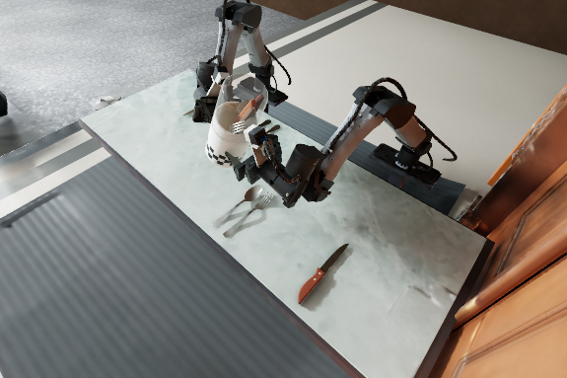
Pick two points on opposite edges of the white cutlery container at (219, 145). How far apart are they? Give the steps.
Physical size ≈ 10.4 cm
Edge pixels: (207, 139), (242, 158)
Size in the image = √((242 - 207)² + (158 - 139)²) = 40 px
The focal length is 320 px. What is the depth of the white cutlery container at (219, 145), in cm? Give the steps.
Depth = focal length × physical size / size in the image = 320 × 10.4 / 40 = 83.2 cm
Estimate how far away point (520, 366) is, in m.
0.423
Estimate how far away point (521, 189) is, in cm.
91.8
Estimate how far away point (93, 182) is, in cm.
138.4
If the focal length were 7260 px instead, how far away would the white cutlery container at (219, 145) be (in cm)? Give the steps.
Depth = focal length × physical size / size in the image = 7260 × 10.4 / 40 = 1887.6 cm
